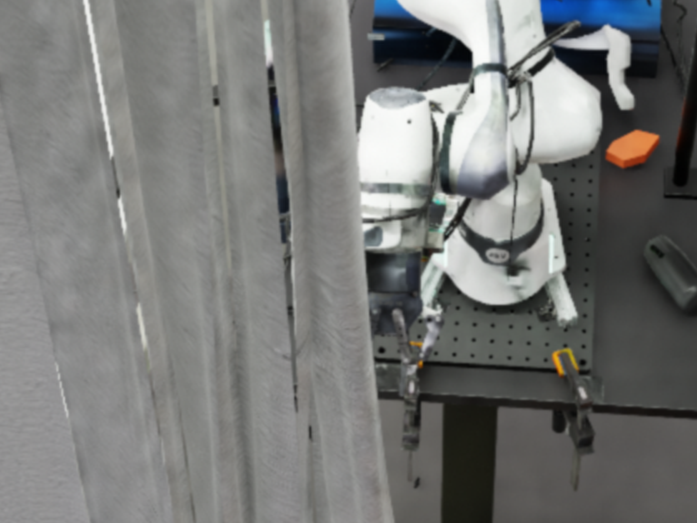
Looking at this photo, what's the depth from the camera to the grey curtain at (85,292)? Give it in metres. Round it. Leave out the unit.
3.1

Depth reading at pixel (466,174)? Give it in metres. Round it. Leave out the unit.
3.4

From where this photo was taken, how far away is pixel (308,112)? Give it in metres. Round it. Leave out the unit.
2.7

